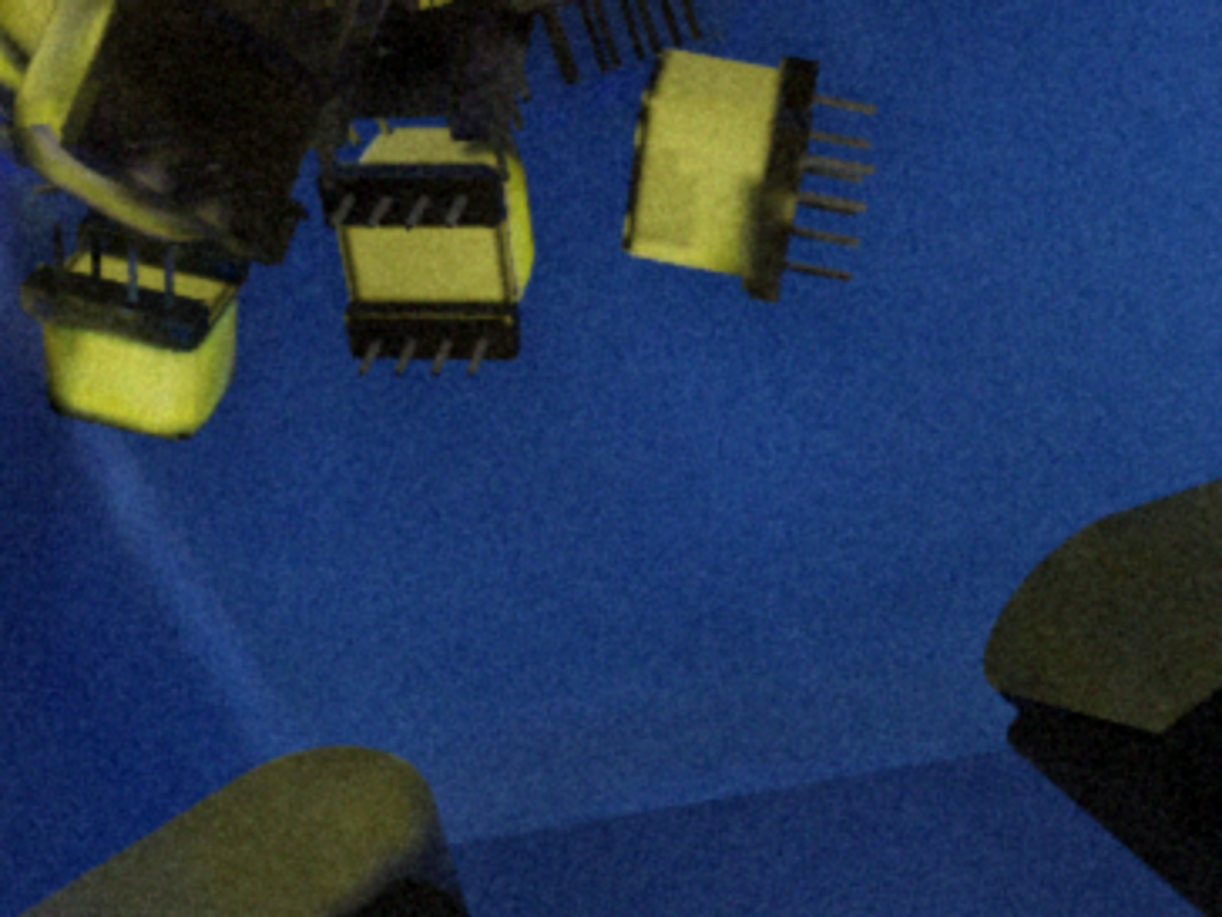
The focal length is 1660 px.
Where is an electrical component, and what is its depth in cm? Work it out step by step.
Position in the image: (686, 172)
Edges: (739, 274), (765, 67)
Size in the image = √((765 - 739)² + (274 - 67)²) = 209 px
True size ≈ 2.0 cm
Distance from the camera = focal length × true size / size in the image = 1660 × 2.0 / 209 = 15.9 cm
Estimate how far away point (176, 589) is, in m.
0.200
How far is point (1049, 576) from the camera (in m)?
0.103
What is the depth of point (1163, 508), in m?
0.097
